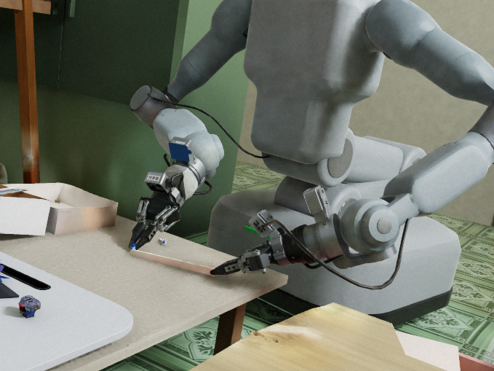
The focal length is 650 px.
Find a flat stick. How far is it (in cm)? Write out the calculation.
Location: (182, 265)
Edges: (129, 252), (210, 271)
Span in the image = √((210 − 129)² + (271 − 252)²) = 83 px
True span ≈ 16.6 cm
Depth = focal length × true span ÷ span in the image = 650 × 16.6 ÷ 83 = 130.0 cm
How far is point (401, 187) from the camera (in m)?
1.06
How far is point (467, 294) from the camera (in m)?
2.10
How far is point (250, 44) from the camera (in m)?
1.52
